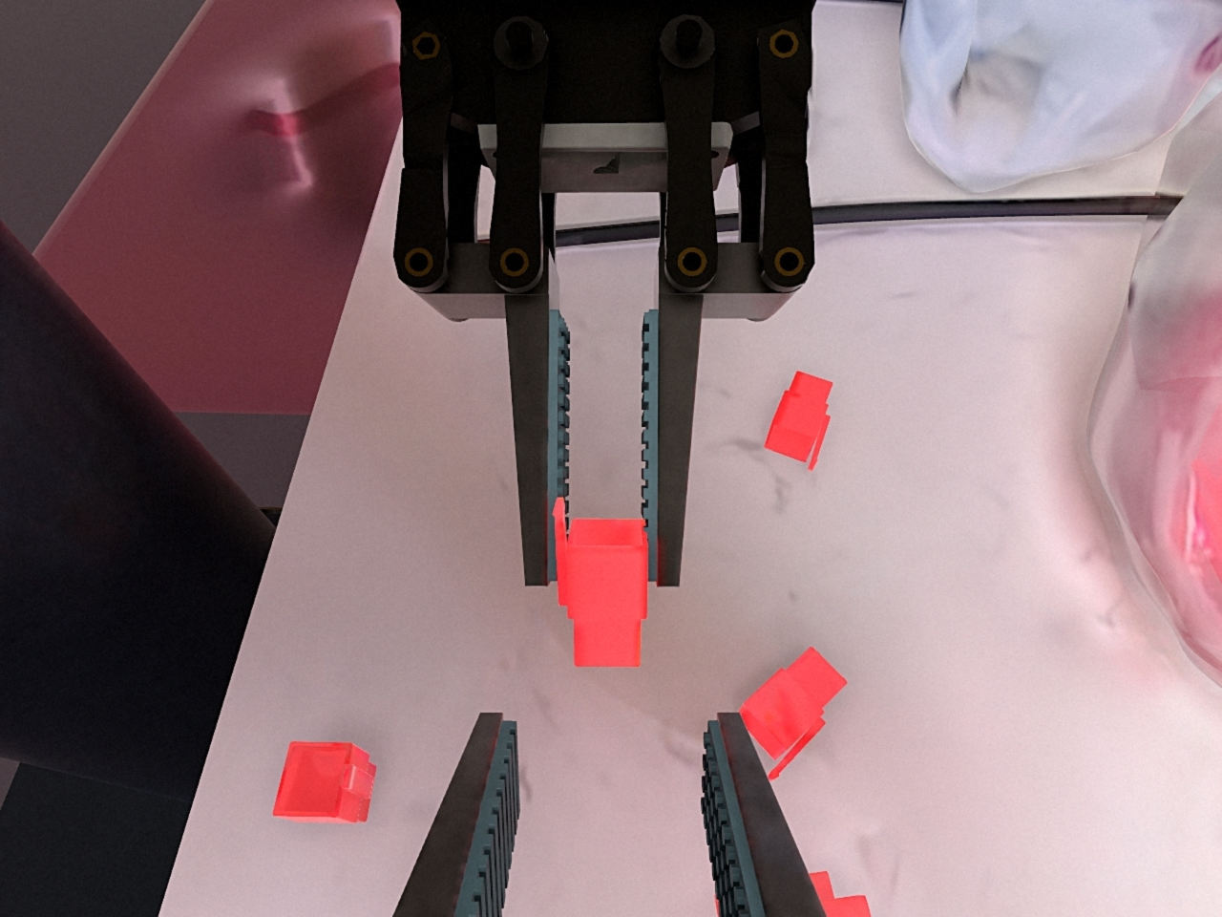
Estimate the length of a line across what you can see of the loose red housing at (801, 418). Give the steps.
Real size ≈ 3.2 cm
Endpoints: (789, 457), (816, 377)
Size in pixels = √((816 − 789)² + (457 − 377)²) = 84 px
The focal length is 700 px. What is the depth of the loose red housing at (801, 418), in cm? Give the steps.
Distance from the camera = focal length × real size ÷ size in pixels = 700 × 3.2 ÷ 84 = 26.7 cm
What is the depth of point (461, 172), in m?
0.181
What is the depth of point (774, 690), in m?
0.205
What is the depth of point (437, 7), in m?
0.153
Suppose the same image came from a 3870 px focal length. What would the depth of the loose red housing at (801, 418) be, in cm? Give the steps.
Distance from the camera = focal length × real size ÷ size in pixels = 3870 × 3.2 ÷ 84 = 147.4 cm
